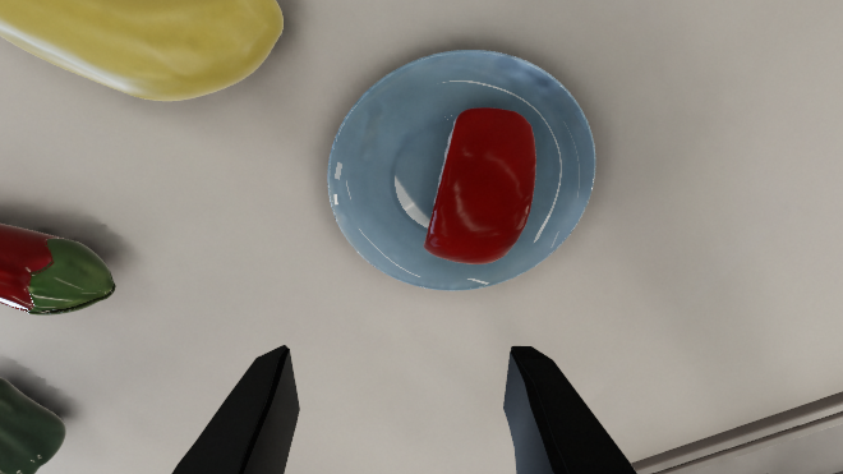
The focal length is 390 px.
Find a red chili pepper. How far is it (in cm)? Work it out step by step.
Location: (79, 281)
Edge pixels: (3, 303), (22, 228)
Span in the image = √((22 − 3)² + (303 − 228)²) = 77 px
True span ≈ 2.7 cm
Depth = focal length × true span ÷ span in the image = 390 × 2.7 ÷ 77 = 13.7 cm
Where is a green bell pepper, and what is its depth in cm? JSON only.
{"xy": [5, 451], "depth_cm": 18.1}
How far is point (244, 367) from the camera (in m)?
0.197
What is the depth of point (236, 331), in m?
0.185
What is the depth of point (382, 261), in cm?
15.6
